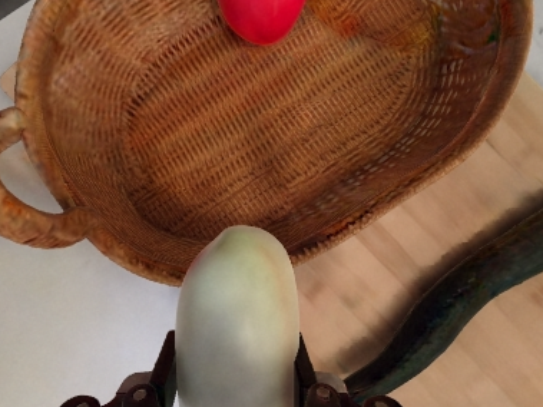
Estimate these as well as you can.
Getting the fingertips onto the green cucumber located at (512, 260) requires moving 22 cm to the right, 1 cm up and 8 cm forward.
